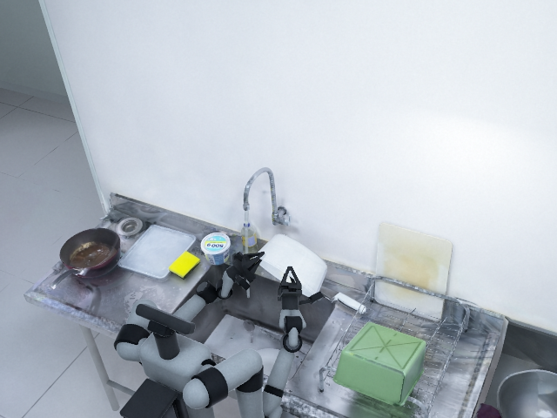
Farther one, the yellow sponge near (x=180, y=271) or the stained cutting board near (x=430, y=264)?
The yellow sponge.

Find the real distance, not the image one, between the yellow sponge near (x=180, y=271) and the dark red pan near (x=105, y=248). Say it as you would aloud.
Thirty-eight centimetres.

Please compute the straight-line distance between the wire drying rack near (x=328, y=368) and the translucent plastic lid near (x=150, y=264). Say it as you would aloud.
Ninety-six centimetres.

